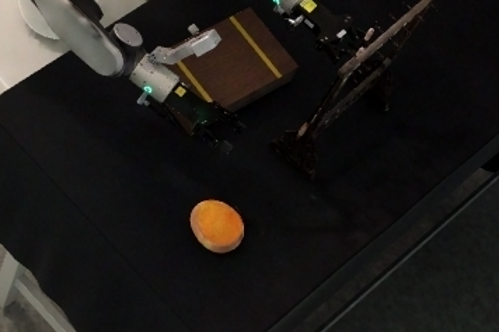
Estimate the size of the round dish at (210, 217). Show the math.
Real span ≈ 9.9 cm
Edge pixels: (190, 226), (243, 226)
Span in the image = 243 − 190 = 53 px
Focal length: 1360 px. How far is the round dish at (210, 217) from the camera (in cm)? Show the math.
Distance = focal length × real span / span in the image = 1360 × 9.9 / 53 = 254.0 cm
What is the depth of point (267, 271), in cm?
248.1
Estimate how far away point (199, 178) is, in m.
2.529
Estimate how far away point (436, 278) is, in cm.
348.0
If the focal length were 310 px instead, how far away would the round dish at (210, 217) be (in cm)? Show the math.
Distance = focal length × real span / span in the image = 310 × 9.9 / 53 = 57.9 cm
